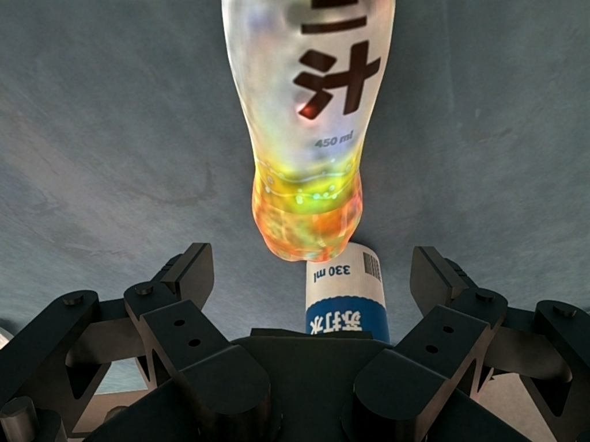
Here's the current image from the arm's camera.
Pixel (x=10, y=146) to the drink bottle seen at (x=321, y=66), how far?
Answer: 0.230 m
in the picture how much farther away pixel (x=294, y=166) is than the drink bottle seen at (x=321, y=66)
Answer: 0.040 m
Quick one: pixel (x=377, y=11) or pixel (x=257, y=315), which is farther out from the camera?
Answer: pixel (x=257, y=315)
I'm trying to figure out if pixel (x=553, y=374) or pixel (x=486, y=425) is closer to the camera. Which?
Answer: pixel (x=486, y=425)
Find the depth of pixel (x=10, y=146).
Answer: 0.232 m
distance from camera to pixel (x=53, y=441)?
Answer: 0.066 m
